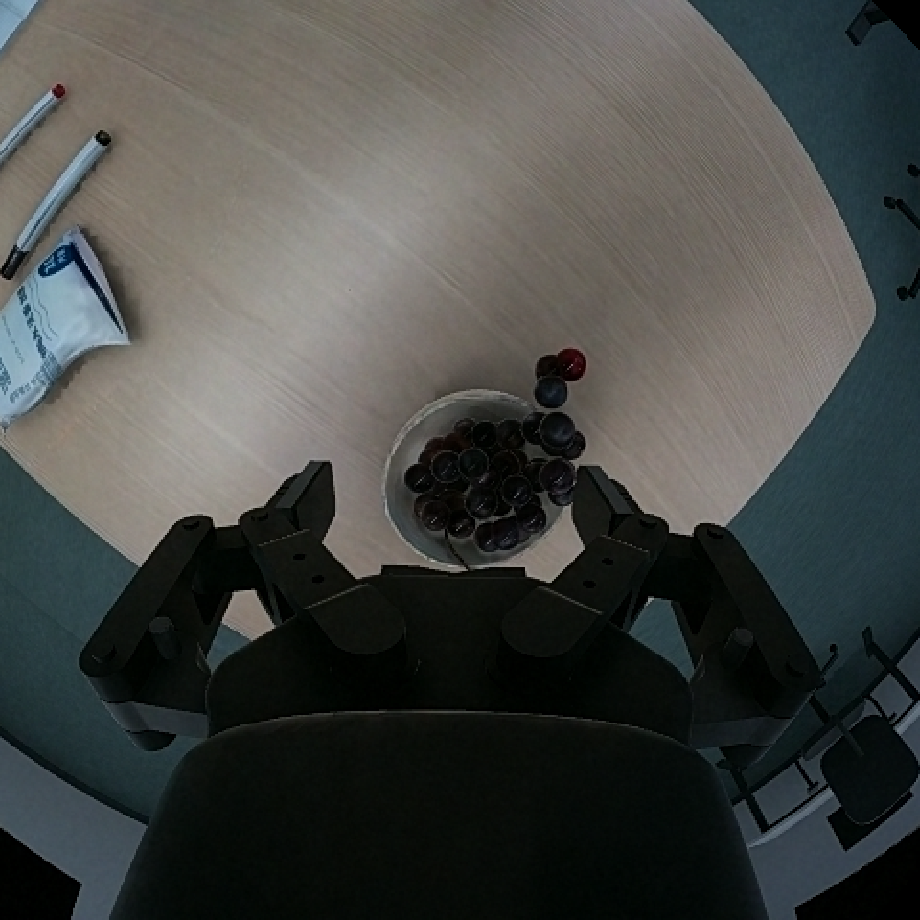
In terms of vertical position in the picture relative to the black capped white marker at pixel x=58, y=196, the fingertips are further down.
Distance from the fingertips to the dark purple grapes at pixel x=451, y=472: 3.7 in.
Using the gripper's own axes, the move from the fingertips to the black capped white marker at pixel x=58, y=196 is 11.4 in left, 6.7 in up and 3.9 in forward.
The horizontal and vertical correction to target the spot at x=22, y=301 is 12.4 in left and 3.7 in up.
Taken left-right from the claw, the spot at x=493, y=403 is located 1.0 in right.
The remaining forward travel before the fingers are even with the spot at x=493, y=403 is 5.0 in.
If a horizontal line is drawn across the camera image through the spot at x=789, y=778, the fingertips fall above it.
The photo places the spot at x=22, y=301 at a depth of 8.2 in.
